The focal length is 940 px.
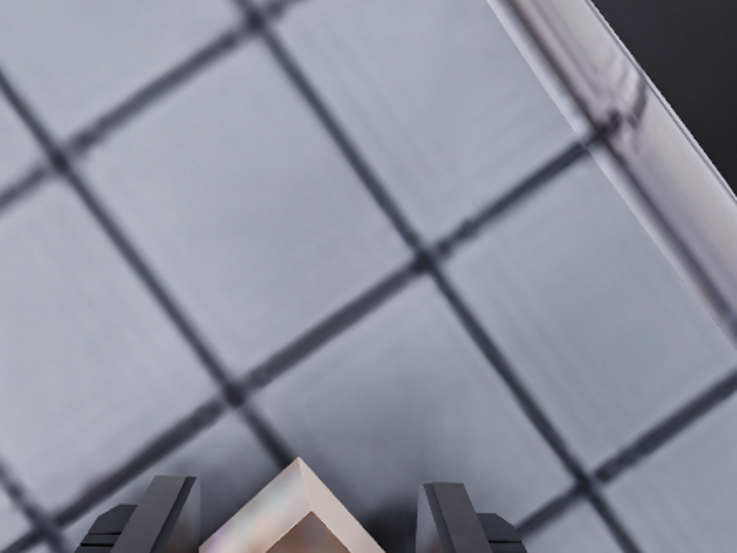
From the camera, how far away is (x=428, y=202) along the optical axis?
157 mm

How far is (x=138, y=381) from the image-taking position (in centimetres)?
15.8

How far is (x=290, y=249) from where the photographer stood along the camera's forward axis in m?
0.157

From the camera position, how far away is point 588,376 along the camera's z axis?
0.531 ft

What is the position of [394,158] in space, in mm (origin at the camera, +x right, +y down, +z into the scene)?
(4, -20, 156)

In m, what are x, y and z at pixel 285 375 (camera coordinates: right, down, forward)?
(-0.014, 0.017, 0.159)

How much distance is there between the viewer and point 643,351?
162 mm

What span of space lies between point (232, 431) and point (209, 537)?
19mm

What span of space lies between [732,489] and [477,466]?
4.5cm

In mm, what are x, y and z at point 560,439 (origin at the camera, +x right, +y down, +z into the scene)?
(33, 28, 163)

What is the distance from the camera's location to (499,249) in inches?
6.25

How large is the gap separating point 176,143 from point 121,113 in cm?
1.0

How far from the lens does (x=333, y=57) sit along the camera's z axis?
0.506ft

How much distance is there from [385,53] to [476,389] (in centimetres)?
5.9

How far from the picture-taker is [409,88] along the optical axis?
0.155 metres

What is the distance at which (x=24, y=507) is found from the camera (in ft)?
0.521

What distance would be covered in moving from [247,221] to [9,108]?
0.043 m
